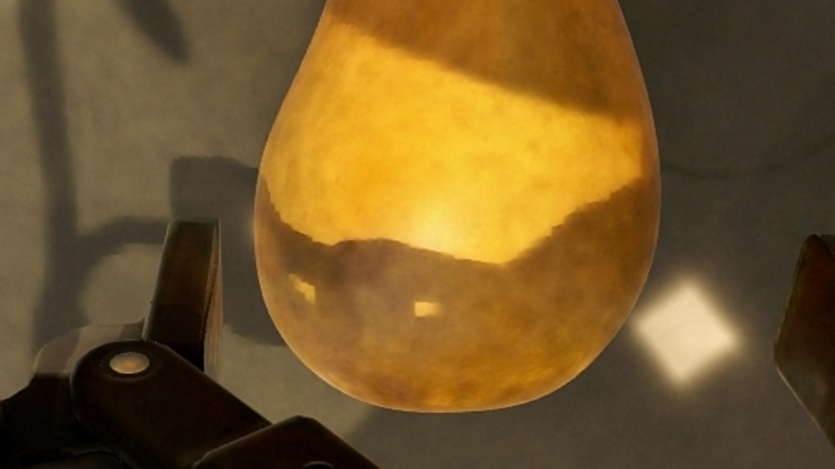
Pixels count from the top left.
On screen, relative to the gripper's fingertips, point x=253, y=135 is higher.
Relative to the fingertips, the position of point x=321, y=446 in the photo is lower.
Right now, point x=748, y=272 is 9 centimetres from the gripper tips.
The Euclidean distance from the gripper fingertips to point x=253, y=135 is 6 centimetres.
